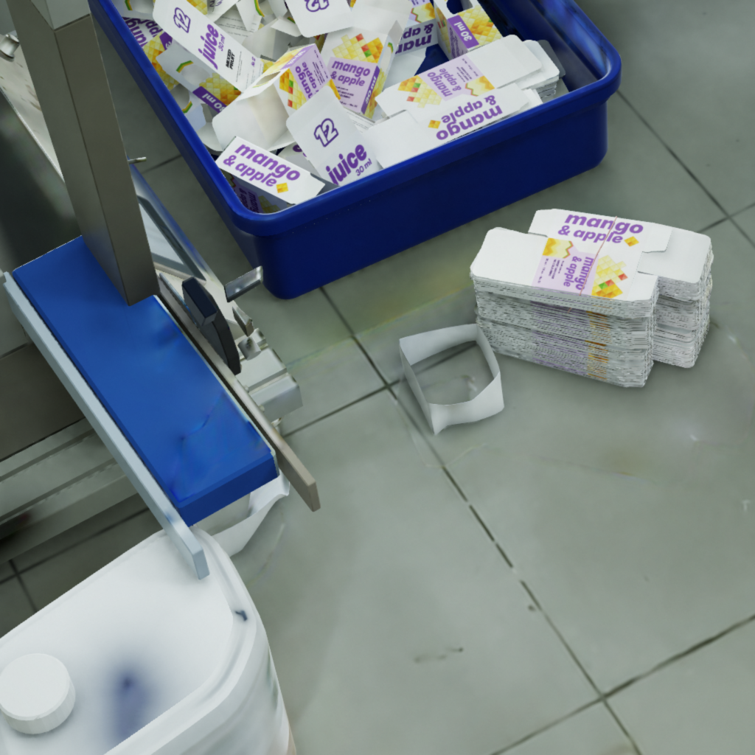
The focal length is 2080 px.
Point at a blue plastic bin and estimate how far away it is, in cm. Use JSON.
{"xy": [571, 133], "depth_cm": 210.6}
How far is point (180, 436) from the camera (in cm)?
163.6
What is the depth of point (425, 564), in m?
1.903
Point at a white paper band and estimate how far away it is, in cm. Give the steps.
Location: (434, 416)
Endpoints: (438, 329), (468, 422)
Span in pixels = √((468 - 438)² + (422 - 329)²) = 98 px
Physical span ≈ 9.6 cm
Distance = focal length · physical span / span in pixels = 2080 · 9.6 / 98 = 203.8 cm
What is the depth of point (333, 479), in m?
1.969
